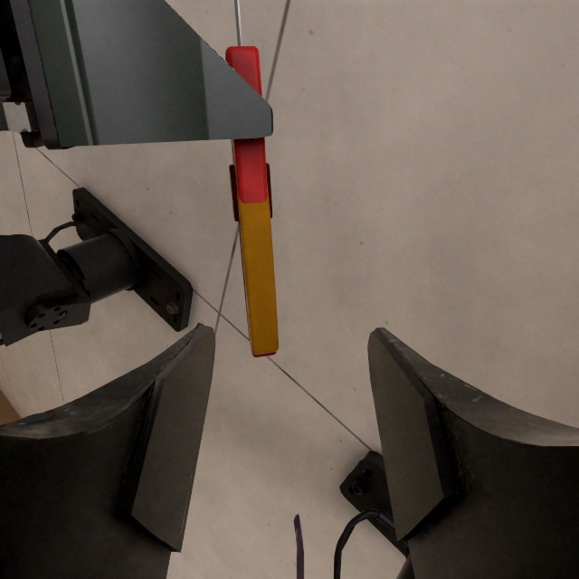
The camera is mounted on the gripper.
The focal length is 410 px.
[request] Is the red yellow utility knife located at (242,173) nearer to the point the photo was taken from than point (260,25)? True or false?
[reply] true
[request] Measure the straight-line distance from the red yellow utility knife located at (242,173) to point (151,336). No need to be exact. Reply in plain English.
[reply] I'd say 15 in.
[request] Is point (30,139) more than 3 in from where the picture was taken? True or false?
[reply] true
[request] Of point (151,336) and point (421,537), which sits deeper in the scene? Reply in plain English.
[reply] Point (151,336) is further away.
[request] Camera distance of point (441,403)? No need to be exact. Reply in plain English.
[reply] 3 in from the camera.
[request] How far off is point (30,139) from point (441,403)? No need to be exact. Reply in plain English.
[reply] It's about 7 in.
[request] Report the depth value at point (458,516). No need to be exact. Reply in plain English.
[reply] Looks like 3 in.
